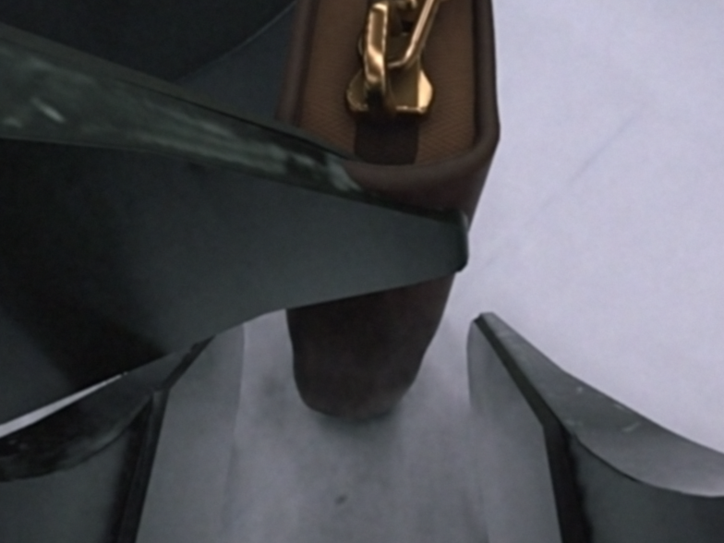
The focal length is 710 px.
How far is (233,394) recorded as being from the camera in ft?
0.466

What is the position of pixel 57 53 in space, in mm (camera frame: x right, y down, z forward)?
(-28, -20, 64)

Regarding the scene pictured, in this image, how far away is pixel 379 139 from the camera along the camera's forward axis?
8.1 centimetres

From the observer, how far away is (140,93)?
0.220ft

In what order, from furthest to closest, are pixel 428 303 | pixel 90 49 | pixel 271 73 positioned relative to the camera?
pixel 90 49
pixel 271 73
pixel 428 303

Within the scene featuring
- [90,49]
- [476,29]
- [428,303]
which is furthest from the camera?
[90,49]

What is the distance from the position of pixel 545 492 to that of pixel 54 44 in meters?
0.076

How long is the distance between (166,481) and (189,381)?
16 millimetres

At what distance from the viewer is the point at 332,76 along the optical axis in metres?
0.081

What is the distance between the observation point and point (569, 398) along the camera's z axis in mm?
98

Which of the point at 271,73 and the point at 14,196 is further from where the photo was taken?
the point at 271,73

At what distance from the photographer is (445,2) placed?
8.4 cm

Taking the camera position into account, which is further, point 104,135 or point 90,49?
point 90,49

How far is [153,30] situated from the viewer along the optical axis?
0.246 m

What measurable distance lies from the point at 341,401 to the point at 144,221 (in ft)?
0.279

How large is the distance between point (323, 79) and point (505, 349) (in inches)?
2.33

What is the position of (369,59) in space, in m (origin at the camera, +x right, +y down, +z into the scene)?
(0.001, -0.022, 0.074)

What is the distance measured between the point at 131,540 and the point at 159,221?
1.57 inches

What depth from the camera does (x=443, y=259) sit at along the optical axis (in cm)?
9.1

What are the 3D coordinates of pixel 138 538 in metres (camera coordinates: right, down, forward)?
(-0.027, 0.032, 0.085)

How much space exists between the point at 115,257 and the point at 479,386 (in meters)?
0.083

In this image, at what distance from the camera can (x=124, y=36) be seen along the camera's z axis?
0.817 ft

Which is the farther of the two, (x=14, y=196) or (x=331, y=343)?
(x=331, y=343)
